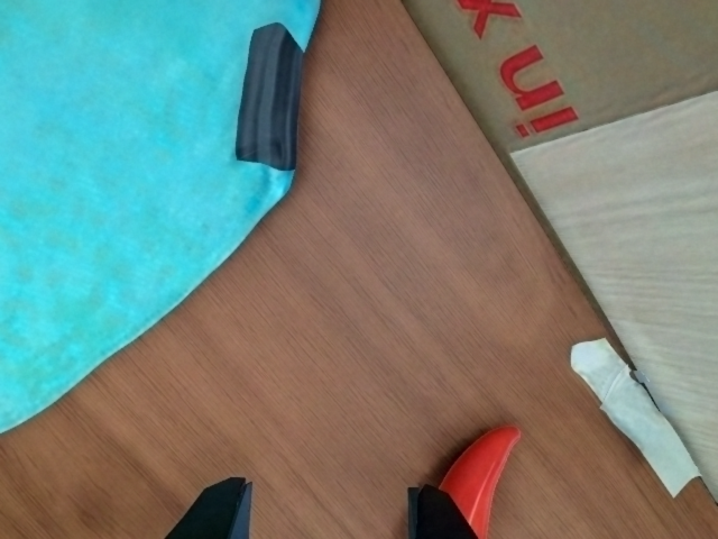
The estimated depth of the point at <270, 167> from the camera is two hundred millimetres.
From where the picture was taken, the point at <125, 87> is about one hundred ninety millimetres away.
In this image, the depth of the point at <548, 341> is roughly two hundred forty-eight millimetres.
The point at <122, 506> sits two hundred millimetres from the camera.
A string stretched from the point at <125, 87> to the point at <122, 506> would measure one hundred fifty-one millimetres.
